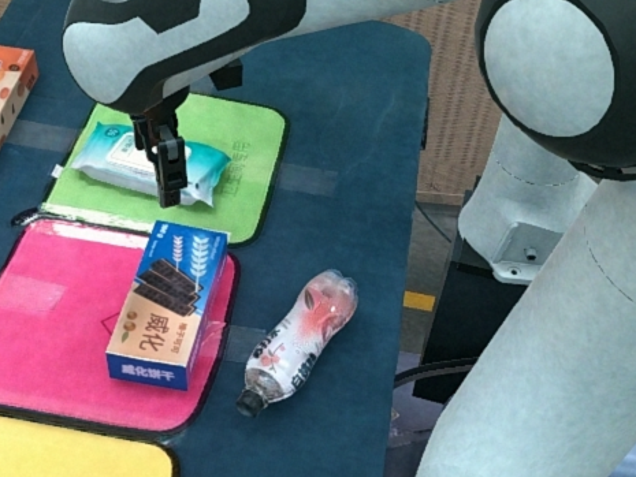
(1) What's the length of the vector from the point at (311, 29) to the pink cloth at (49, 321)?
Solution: Roughly 66.0 centimetres.
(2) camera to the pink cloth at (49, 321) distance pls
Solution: It's 110.9 centimetres away.
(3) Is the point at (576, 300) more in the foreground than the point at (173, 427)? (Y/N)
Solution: Y
